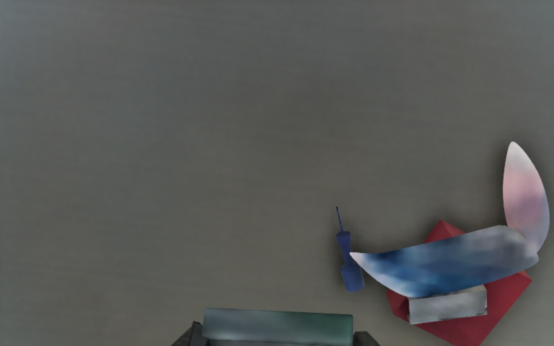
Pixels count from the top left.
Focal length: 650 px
Are the gripper fingertips closer than 7 cm to the silver block seen at (454, 300)? Yes or no?
no
